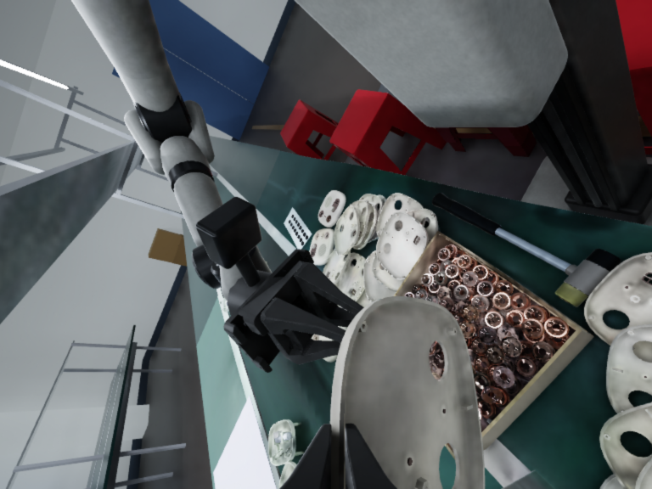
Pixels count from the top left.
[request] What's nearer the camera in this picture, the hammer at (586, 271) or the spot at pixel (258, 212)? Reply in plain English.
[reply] From the camera's viewpoint, the closer of the hammer at (586, 271) and the spot at pixel (258, 212) is the hammer at (586, 271).
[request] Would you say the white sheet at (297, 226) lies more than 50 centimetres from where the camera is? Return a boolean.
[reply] true
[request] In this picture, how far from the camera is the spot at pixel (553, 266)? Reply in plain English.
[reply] The distance from the camera to the spot at pixel (553, 266) is 33.1 centimetres.
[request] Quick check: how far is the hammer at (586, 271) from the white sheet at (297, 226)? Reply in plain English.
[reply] A string stretched from the hammer at (586, 271) to the white sheet at (297, 226) would measure 74.4 centimetres.
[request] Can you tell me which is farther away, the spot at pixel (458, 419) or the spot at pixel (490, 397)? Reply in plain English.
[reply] Comparing the spot at pixel (458, 419) with the spot at pixel (490, 397), the object at greater depth is the spot at pixel (490, 397).
